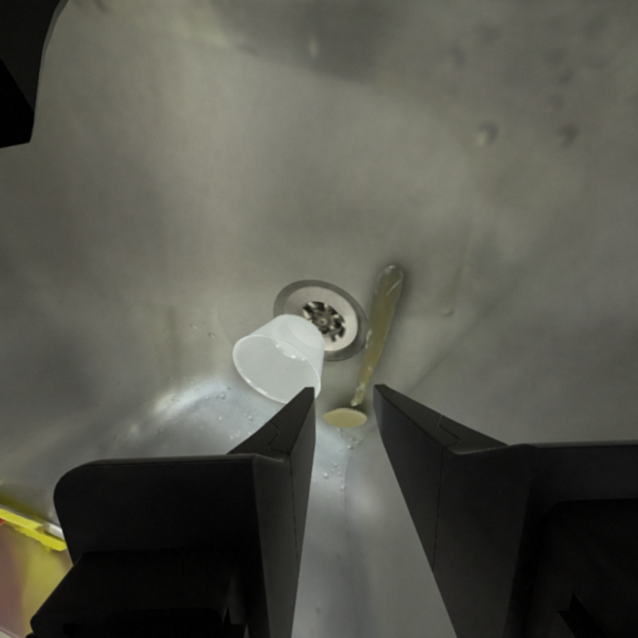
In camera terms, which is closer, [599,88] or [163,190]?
[599,88]

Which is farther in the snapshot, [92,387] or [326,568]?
[326,568]

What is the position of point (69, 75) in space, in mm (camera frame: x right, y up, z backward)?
(-109, 106, -112)

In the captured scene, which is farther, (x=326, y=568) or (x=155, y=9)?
(x=326, y=568)

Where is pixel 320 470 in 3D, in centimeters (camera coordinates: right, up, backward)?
(0.1, -17.7, -30.1)

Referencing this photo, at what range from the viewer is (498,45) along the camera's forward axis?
0.088 m

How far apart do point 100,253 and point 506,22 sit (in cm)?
22.0

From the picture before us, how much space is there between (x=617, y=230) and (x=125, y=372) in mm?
337

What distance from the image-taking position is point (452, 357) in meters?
0.175

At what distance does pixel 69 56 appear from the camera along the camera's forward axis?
10.9 centimetres

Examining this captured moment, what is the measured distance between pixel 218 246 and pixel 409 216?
130mm

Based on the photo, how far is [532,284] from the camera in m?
0.133

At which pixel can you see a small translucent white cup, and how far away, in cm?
[287,337], 16.8 cm

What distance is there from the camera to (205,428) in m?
0.308

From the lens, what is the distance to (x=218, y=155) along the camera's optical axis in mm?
147

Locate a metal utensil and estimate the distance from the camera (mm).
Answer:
(379, 328), 169 mm

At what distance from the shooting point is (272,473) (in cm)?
4.5

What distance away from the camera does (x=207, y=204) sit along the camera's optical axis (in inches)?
6.57

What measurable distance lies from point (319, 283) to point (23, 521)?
286 mm
